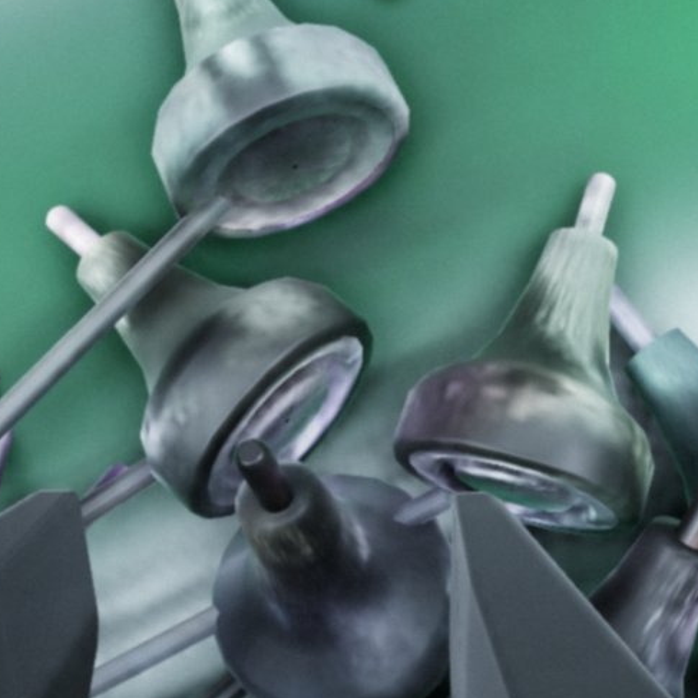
The camera sees the dark bell-shaped cone @ (x=326, y=625) at a depth of 108 mm.
The image puts the grey bell-shaped cone @ (x=460, y=424) at a depth of 107 mm.
The grey bell-shaped cone @ (x=460, y=424) lies at a distance from pixel (x=563, y=300) of about 20 mm.
Relative to the camera, pixel (x=641, y=346) sits at a depth of 124 mm.
The distance from pixel (x=178, y=407) to the dark bell-shaped cone @ (x=326, y=625) is 25 mm.
The distance between the lens and pixel (x=532, y=59) is 130 mm.
The depth at pixel (x=563, y=300) is 117 mm.
